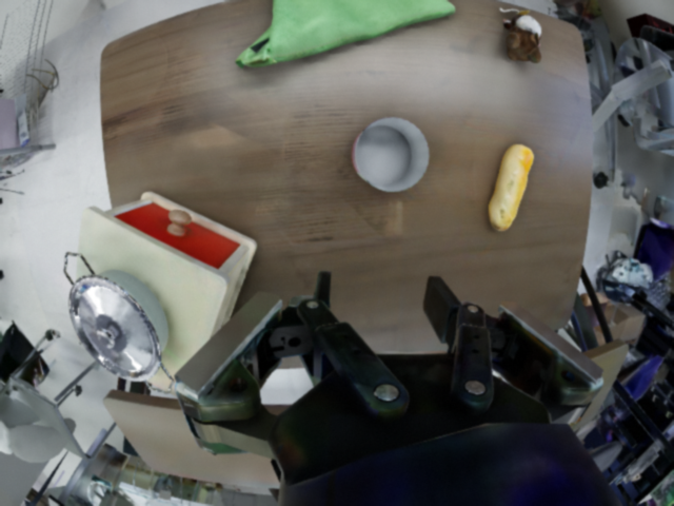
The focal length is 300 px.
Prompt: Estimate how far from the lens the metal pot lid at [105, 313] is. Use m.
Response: 0.180 meters

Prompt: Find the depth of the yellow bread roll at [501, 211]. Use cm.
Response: 28.7 centimeters

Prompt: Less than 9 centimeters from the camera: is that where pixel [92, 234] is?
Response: No

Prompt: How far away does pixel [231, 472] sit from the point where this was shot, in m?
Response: 0.266 meters

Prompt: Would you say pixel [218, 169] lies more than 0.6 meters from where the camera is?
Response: No

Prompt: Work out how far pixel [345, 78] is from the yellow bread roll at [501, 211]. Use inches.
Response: 8.4 inches

